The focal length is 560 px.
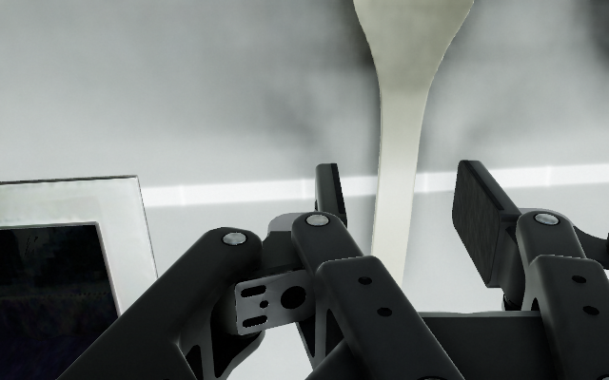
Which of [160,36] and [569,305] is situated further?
[160,36]

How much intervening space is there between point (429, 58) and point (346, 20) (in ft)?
0.08

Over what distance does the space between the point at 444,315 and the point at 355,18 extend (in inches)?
3.61

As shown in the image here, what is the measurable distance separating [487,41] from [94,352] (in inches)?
5.20

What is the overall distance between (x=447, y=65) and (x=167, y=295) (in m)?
0.11

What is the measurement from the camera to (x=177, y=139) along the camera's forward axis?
0.568 ft

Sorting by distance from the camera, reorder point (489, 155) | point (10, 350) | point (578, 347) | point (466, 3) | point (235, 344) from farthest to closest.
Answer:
point (10, 350), point (489, 155), point (466, 3), point (235, 344), point (578, 347)

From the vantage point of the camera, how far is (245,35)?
0.16m

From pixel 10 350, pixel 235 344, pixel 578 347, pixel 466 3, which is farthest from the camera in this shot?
pixel 10 350

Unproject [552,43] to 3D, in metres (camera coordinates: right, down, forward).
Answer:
(0.072, -0.043, 0.162)

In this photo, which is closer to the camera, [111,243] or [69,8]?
[69,8]

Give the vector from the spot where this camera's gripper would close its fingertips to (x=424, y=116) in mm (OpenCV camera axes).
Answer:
(9, -22, -2)

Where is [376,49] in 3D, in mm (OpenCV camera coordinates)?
(20, -39, 155)

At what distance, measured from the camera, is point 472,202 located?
0.16 meters

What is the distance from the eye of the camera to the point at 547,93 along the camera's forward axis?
16.9 cm

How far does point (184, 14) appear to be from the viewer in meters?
0.16

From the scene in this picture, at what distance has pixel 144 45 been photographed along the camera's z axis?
16.0 centimetres

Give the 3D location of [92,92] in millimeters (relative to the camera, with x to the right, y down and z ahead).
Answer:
(-63, -29, 166)

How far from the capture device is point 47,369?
0.62m

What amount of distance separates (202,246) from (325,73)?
0.07 m

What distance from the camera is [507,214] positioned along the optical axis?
0.14m

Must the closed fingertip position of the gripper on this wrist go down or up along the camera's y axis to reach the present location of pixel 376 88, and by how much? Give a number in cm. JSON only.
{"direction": "up", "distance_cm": 3.0}

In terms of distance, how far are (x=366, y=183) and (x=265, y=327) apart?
0.234ft

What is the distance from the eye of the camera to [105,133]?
0.564 feet

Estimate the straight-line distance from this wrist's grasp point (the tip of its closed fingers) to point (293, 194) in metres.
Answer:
0.03

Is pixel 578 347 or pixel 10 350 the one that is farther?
pixel 10 350

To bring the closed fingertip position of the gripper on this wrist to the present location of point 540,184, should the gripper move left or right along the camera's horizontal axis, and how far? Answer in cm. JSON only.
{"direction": "right", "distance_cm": 4.9}
